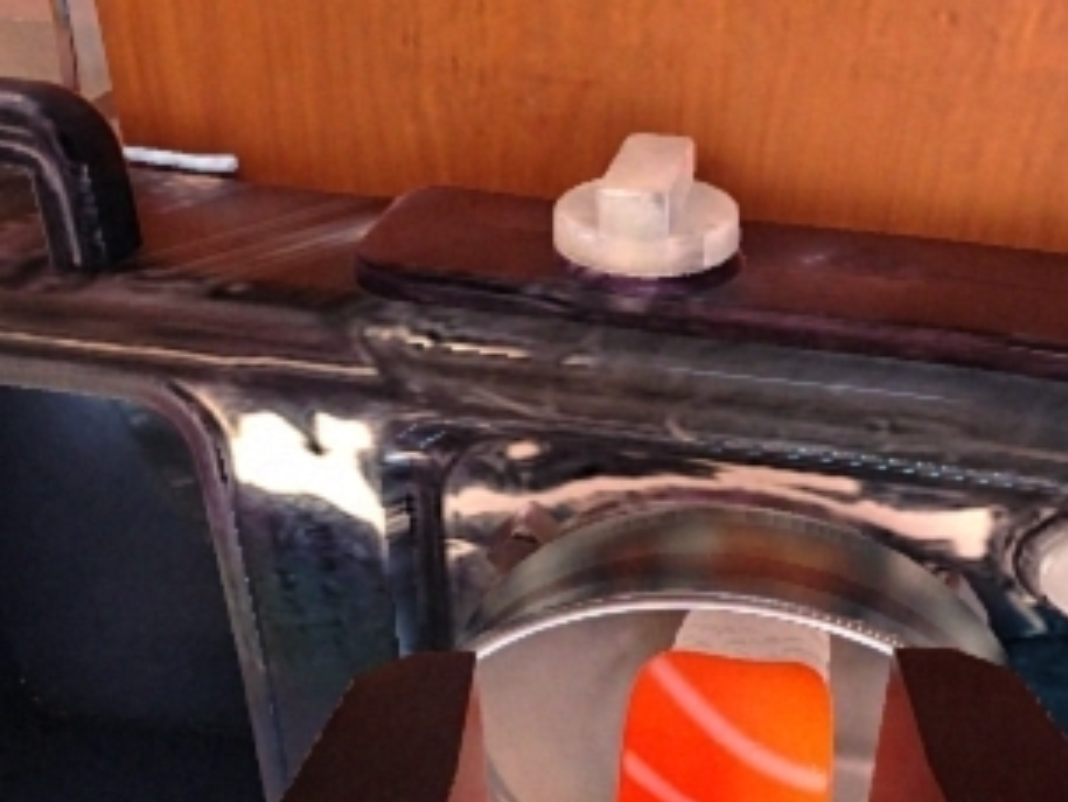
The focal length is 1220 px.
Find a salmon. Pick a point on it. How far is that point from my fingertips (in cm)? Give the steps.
Where the fingertips would meet: pixel (683, 736), depth ≈ 11.9 cm
Salmon: pixel (719, 723), depth ≈ 15.7 cm
Ahead = object depth − fingertip depth = 15.7 − 11.9 = 3.8 cm
Right of the fingertips ≈ 0.7 cm
Down from the fingertips ≈ 0.7 cm
Total distance = √(ahead² + right² + down²) = √(3.8² + 0.7² + 0.7²) = 3.9 cm
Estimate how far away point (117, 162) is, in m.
0.172
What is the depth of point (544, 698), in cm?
18.9
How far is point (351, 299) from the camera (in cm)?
17.1
